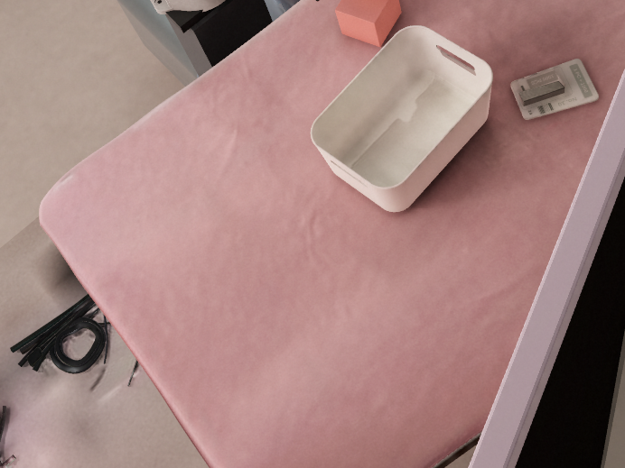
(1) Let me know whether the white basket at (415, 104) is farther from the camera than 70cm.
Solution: Yes.
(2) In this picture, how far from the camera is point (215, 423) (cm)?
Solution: Its depth is about 145cm.
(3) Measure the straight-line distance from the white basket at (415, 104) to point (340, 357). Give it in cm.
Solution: About 42cm apart.
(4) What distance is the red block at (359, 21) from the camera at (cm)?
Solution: Approximately 161cm.
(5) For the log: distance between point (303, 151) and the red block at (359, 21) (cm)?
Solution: I'd say 22cm.
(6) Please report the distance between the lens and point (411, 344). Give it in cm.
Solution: It's about 144cm away.
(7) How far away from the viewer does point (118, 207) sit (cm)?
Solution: 163cm, roughly.
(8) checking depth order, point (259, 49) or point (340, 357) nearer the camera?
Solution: Point (340, 357) is the nearer one.
